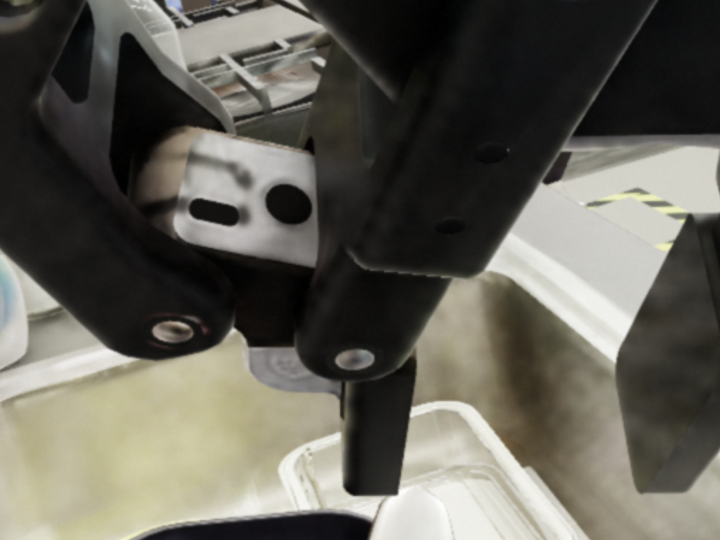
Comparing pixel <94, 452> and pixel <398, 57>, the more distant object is pixel <94, 452>.
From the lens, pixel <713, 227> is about 14 cm away.
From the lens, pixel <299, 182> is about 12 cm away.
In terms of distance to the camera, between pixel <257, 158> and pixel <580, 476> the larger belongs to pixel <580, 476>.
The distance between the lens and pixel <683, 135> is 10 cm.
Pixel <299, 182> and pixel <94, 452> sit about 67 cm from each other.
